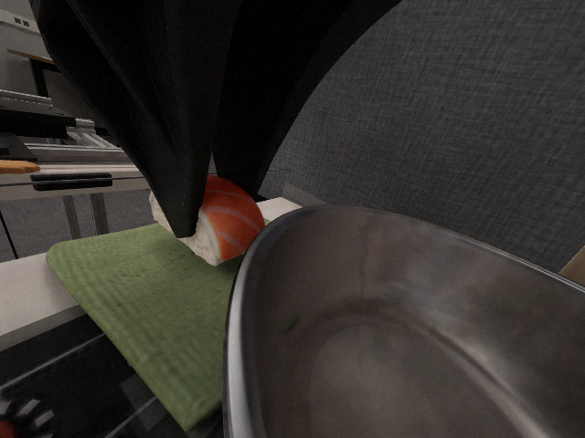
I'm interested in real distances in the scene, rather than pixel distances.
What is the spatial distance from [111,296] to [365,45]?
1.016 feet

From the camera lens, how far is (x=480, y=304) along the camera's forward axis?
0.090 metres

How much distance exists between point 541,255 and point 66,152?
1.558 ft

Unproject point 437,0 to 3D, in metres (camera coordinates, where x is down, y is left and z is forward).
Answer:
(-0.205, -0.135, 0.191)

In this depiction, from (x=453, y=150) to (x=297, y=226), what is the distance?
0.227 metres

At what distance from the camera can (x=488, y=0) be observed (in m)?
0.175

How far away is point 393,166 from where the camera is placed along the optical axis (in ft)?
0.794

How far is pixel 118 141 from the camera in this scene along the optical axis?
0.252 feet

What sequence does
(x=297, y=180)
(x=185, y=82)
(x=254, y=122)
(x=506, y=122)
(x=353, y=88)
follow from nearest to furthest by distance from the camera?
(x=185, y=82) < (x=254, y=122) < (x=506, y=122) < (x=353, y=88) < (x=297, y=180)

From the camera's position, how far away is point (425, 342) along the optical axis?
9.3 cm

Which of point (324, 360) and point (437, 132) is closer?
point (324, 360)

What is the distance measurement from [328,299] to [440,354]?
52mm

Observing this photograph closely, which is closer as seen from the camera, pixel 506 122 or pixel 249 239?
pixel 249 239

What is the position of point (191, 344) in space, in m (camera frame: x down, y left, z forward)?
(0.038, 0.031, 0.062)

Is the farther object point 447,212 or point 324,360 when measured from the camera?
point 447,212

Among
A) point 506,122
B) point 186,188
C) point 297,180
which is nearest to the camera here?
point 186,188

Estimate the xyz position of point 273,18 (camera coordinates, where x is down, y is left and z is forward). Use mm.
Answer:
(-80, 7, 81)

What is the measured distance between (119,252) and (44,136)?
0.835 feet

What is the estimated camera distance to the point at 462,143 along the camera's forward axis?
20.4 centimetres

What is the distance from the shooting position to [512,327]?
8.2cm

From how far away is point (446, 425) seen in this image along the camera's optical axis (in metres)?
0.065

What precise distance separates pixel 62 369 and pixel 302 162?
0.956ft

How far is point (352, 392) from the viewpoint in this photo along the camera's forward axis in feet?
0.221
